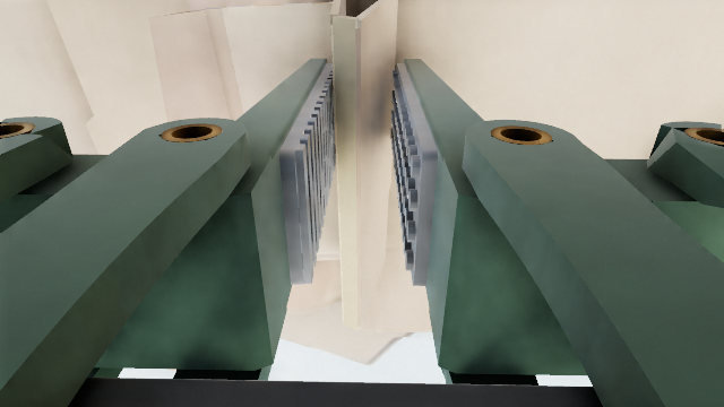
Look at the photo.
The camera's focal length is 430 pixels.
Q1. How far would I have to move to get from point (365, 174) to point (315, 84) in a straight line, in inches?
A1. 1.1 in

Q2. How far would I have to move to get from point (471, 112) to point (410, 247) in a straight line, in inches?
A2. 0.9 in

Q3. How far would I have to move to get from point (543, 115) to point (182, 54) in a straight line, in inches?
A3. 4.3 in

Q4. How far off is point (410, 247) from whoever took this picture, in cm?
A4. 6.8 cm

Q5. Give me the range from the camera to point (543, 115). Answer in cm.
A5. 13.6 cm

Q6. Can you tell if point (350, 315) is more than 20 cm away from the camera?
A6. no

